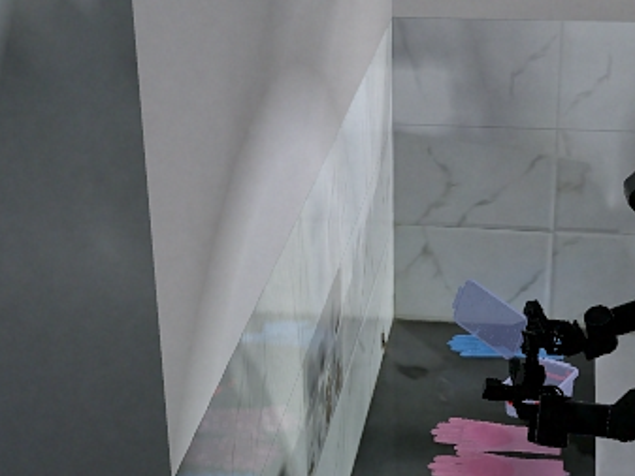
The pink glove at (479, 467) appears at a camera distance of 11.4 feet.
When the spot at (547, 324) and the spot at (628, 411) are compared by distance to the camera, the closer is the spot at (628, 411).
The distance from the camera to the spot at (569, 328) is 12.4 feet.
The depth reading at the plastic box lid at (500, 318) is 11.9 feet.
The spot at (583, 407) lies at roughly 10.6 feet from the camera.
